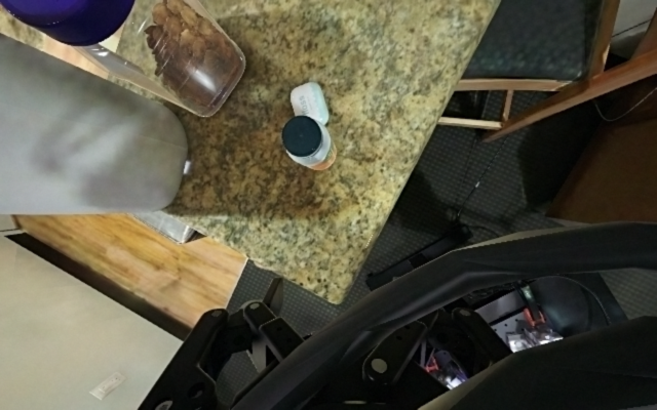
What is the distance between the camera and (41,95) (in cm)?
18.6

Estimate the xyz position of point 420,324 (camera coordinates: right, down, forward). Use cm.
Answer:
(4.4, 5.7, 10.6)

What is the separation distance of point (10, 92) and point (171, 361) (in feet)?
0.810

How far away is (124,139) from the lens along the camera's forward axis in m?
0.249

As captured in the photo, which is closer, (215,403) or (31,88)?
(215,403)

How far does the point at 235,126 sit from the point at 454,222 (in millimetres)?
1241

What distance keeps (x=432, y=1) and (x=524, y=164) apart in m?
1.245

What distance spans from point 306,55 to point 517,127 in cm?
99.4

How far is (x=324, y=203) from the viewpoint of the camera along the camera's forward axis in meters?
0.324

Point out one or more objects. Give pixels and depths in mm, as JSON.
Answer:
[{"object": "clear jar", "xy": [178, 44], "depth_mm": 223}]

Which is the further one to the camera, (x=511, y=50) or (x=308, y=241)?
(x=511, y=50)

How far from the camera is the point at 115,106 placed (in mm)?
243

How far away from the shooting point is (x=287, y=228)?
1.098 feet

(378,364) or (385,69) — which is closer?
(378,364)

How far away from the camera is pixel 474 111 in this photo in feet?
3.835

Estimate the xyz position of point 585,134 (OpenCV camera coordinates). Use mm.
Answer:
(1293, -354, 1111)

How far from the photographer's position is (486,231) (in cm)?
120.5

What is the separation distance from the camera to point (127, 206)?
0.299 m
